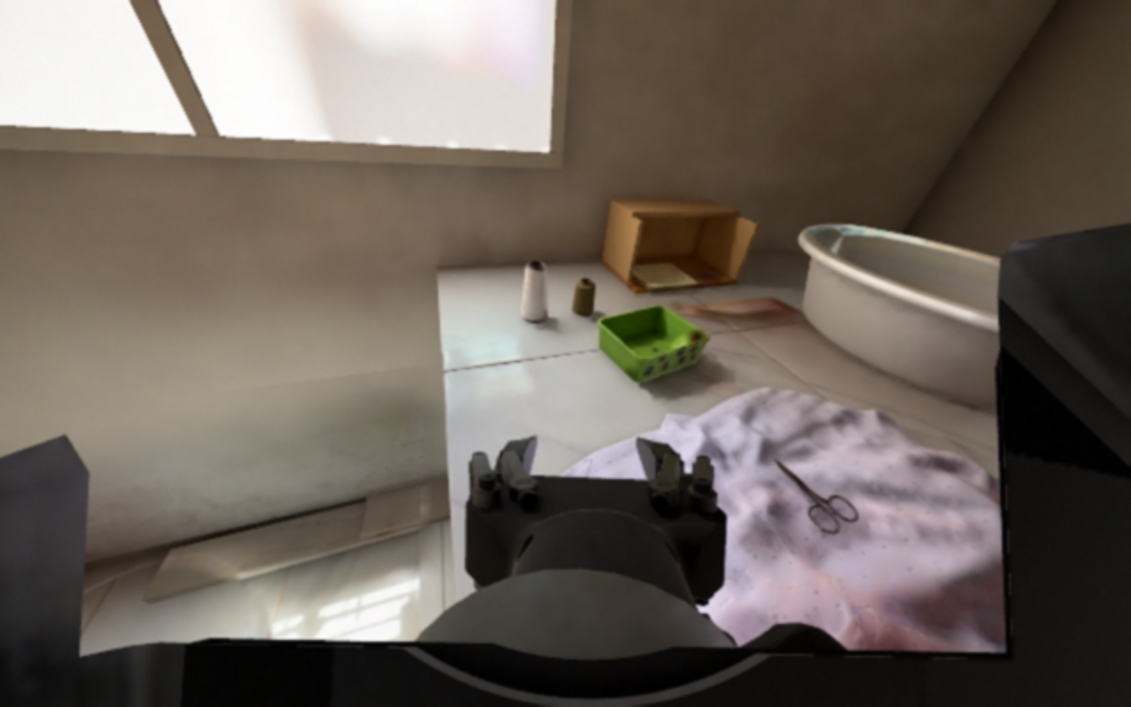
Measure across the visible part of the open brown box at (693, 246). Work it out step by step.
Actual size ≈ 35.3 cm
Edge pixels: (604, 246), (751, 246)
Size in the image = 751 - 604 = 147 px
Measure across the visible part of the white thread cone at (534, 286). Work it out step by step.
Actual size ≈ 11.2 cm
Edge pixels: (534, 261), (534, 323)
Size in the image = 323 - 261 = 62 px
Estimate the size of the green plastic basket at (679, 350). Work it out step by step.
Actual size ≈ 16.4 cm
Edge pixels: (606, 354), (700, 330)
Size in the image = sqrt((700 - 606)^2 + (354 - 330)^2) = 97 px
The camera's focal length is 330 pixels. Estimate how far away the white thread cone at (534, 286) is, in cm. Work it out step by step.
Distance from the camera = focal length * actual size / size in the image = 330 * 11.2 / 62 = 59.6 cm
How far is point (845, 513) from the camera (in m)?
0.329
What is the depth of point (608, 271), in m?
0.861
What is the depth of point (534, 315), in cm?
61.5
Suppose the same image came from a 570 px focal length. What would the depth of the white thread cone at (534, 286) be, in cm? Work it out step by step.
Distance from the camera = focal length * actual size / size in the image = 570 * 11.2 / 62 = 103.0 cm
